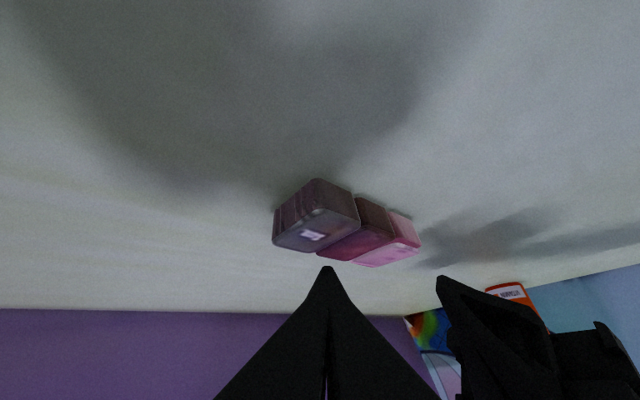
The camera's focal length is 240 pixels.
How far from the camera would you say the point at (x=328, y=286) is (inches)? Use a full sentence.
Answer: Relative to the camera, the point at (x=328, y=286) sits at a depth of 3.4 in.
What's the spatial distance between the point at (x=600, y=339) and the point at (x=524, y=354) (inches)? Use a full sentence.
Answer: Measured in 3D, the distance from the point at (x=600, y=339) to the point at (x=524, y=354) is 2.1 in.
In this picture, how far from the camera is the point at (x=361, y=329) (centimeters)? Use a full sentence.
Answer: In this image, the depth of the point at (x=361, y=329) is roughly 6.1 cm.
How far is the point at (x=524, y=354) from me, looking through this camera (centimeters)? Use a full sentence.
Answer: The depth of the point at (x=524, y=354) is 14.7 cm.
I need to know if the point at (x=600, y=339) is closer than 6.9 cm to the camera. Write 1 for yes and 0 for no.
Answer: 0
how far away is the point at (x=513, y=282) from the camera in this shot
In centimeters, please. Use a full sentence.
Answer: From where the picture was taken, the point at (x=513, y=282) is about 36.2 cm away.
